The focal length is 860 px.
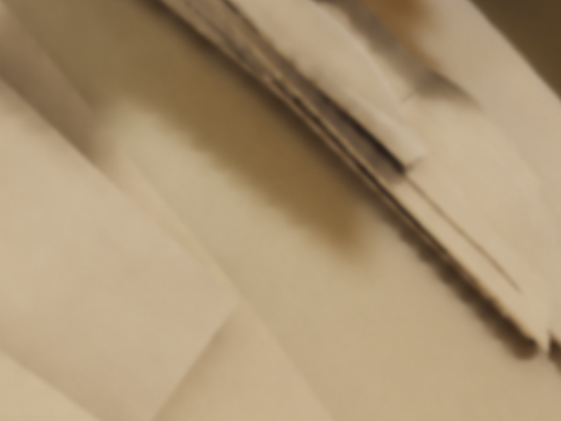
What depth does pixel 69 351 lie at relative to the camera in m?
0.11

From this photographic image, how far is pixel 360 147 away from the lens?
0.731 ft

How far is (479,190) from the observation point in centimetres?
26.3

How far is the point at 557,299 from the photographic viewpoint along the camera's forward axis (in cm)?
25.1

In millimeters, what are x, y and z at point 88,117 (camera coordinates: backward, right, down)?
(-161, -35, -17)

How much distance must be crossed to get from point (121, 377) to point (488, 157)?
205 mm

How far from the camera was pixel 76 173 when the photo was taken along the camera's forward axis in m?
0.14

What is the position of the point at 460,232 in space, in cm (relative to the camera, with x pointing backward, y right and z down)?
(-23.0, 4.9, 0.6)

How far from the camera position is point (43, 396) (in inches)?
3.93

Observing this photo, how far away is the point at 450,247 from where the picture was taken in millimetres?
218

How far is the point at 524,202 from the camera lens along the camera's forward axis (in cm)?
28.9

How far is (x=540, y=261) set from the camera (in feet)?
0.87

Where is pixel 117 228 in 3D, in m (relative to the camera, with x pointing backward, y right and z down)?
(-0.135, -0.025, 0.003)
